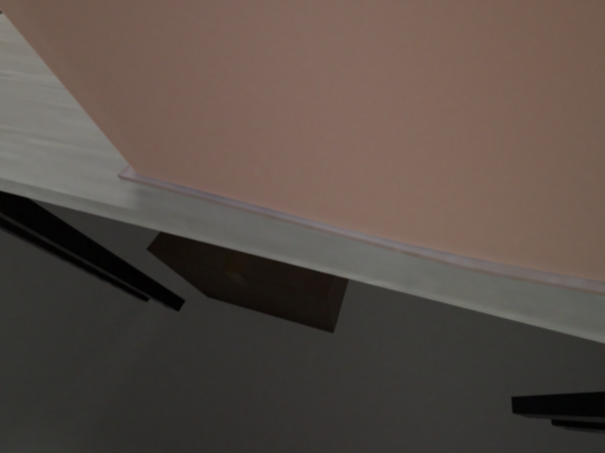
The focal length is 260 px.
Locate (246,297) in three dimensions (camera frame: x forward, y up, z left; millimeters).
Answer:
(801, -206, 146)

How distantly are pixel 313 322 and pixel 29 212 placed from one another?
25.68 inches

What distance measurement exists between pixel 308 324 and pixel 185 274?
1.276 feet

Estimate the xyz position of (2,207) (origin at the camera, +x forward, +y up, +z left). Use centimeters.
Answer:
(52.6, 3.2, 47.8)

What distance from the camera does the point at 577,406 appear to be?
1.416 ft

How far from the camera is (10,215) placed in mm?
537

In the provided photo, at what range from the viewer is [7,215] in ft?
1.755

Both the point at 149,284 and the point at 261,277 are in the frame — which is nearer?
the point at 261,277

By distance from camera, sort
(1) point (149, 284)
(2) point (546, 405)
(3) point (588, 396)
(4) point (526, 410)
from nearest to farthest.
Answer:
(3) point (588, 396) < (2) point (546, 405) < (4) point (526, 410) < (1) point (149, 284)

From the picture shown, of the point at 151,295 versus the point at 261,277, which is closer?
the point at 261,277

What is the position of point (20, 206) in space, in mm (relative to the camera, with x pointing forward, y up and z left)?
(546, 36, 470)

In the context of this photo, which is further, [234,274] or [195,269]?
[195,269]

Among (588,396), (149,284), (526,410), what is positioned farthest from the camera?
(149,284)

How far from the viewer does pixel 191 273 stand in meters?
0.772

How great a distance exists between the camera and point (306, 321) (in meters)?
0.819

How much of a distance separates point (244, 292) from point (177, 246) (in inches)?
8.02

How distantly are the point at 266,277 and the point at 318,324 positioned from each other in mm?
289

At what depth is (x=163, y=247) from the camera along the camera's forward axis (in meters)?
0.707

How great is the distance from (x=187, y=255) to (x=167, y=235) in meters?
0.092

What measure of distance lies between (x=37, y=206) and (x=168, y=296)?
435mm

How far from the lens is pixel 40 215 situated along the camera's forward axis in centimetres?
57.4

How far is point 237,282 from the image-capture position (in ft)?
2.279

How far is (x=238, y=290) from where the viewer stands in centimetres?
76.6
